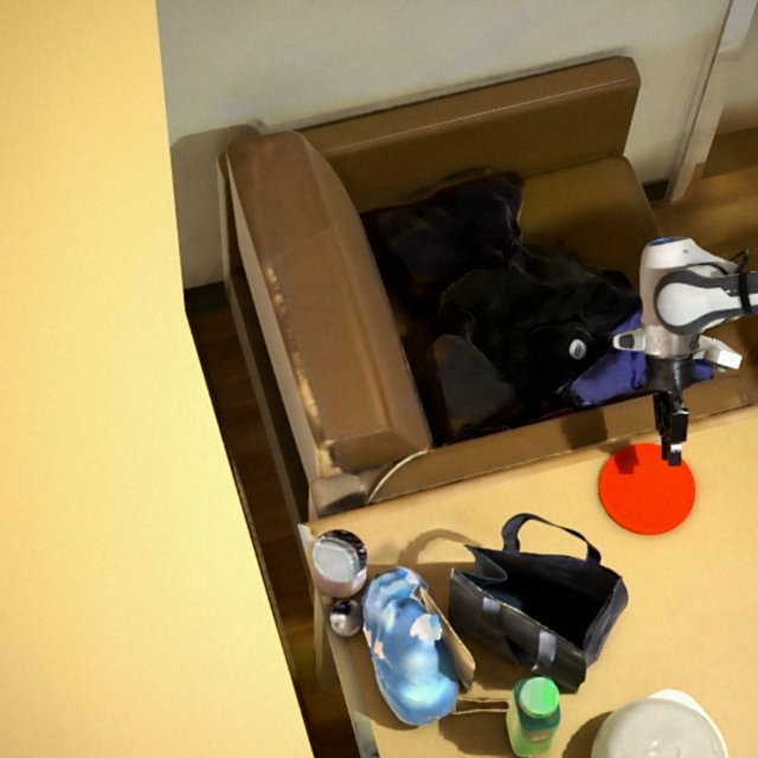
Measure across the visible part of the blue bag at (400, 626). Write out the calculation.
Physical span ≈ 24.6 cm
Edges: (382, 571), (432, 722)
Apparent span = √((432 − 382)² + (722 − 571)²) = 159 px
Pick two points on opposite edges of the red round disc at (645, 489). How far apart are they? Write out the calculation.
Physical span ≈ 15.8 cm
Edges: (605, 464), (688, 516)
Apparent span = √((688 − 605)² + (516 − 464)²) = 98 px
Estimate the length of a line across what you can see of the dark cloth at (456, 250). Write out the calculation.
Physical span ≈ 26.6 cm
Edges: (382, 273), (522, 231)
Apparent span = √((522 − 382)² + (273 − 231)²) = 146 px
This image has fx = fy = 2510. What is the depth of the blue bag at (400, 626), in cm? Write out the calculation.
Depth = focal length × physical span ÷ apparent span = 2510 × 24.6 ÷ 159 = 388.3 cm
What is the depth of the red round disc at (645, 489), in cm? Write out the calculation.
Depth = focal length × physical span ÷ apparent span = 2510 × 15.8 ÷ 98 = 404.7 cm
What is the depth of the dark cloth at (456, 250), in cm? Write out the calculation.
Depth = focal length × physical span ÷ apparent span = 2510 × 26.6 ÷ 146 = 457.3 cm
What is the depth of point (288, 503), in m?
4.70
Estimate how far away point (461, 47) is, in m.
4.35
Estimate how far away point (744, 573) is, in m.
4.03
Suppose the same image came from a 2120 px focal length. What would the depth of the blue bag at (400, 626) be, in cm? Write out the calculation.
Depth = focal length × physical span ÷ apparent span = 2120 × 24.6 ÷ 159 = 328.0 cm
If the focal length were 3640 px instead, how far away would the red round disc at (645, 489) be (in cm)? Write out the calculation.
Depth = focal length × physical span ÷ apparent span = 3640 × 15.8 ÷ 98 = 586.9 cm
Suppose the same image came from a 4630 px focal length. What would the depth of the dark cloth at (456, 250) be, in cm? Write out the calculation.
Depth = focal length × physical span ÷ apparent span = 4630 × 26.6 ÷ 146 = 843.5 cm
